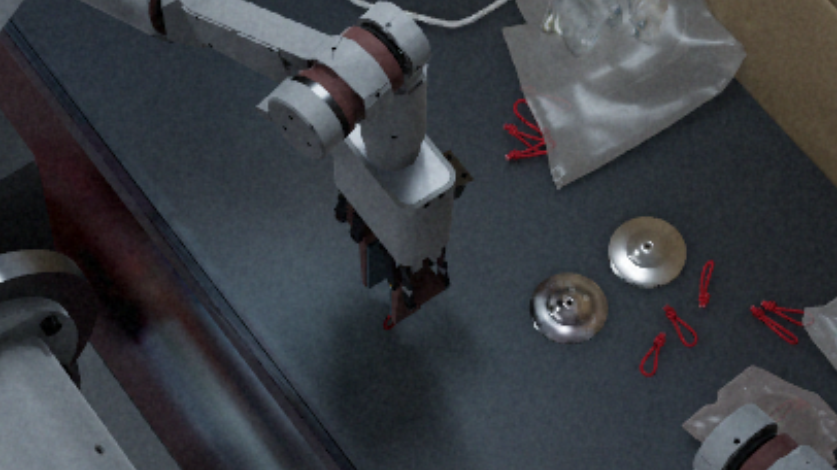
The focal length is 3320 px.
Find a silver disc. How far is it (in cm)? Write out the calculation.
Position in the image: (642, 271)
Endpoints: (620, 224), (674, 278)
Size in the image = √((674 - 620)² + (278 - 224)²) = 76 px
True size ≈ 5.3 cm
Distance = focal length · true size / size in the image = 3320 · 5.3 / 76 = 231.5 cm
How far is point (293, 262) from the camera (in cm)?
227.5
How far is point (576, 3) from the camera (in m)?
2.333
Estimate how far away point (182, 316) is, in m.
3.082
